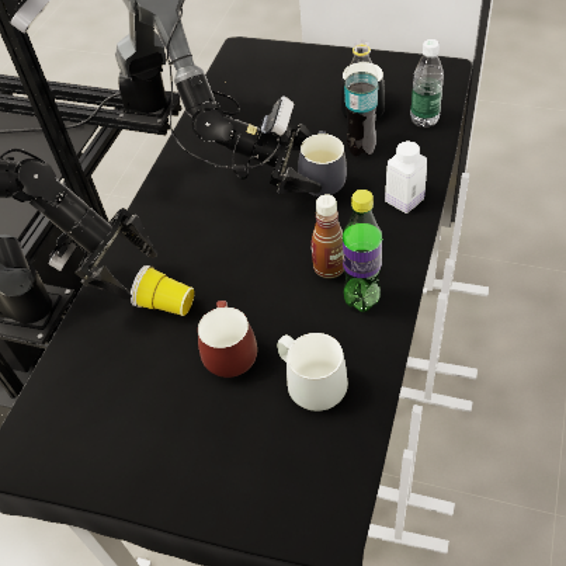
- How far back from the lens is the red mug near (224, 336)? Tell me briefly.
- Depth: 120 centimeters.
- I need the width of the white mug near (315, 361). Tell me briefly.
- About 9 centimeters, judging by the image.
- The green soda bottle near (358, 229) and the cola bottle near (365, 86): which of them is farther from the lens? Tell me briefly.
- Probably the cola bottle.
- Tell me how far it is between the yellow paper cup near (165, 292) and the white container near (405, 190). Tell me briefly.
- Roughly 47 centimeters in a straight line.
